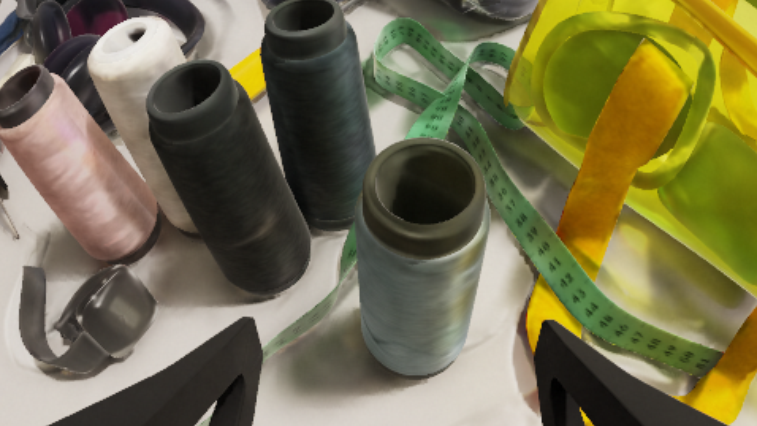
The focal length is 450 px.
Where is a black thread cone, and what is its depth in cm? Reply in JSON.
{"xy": [203, 149], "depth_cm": 13.5}
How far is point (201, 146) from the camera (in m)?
0.134
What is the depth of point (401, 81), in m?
0.289
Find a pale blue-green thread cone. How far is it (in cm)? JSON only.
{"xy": [406, 285], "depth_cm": 11.8}
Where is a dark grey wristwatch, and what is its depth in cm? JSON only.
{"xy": [122, 322], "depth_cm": 18.9}
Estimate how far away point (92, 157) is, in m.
0.175
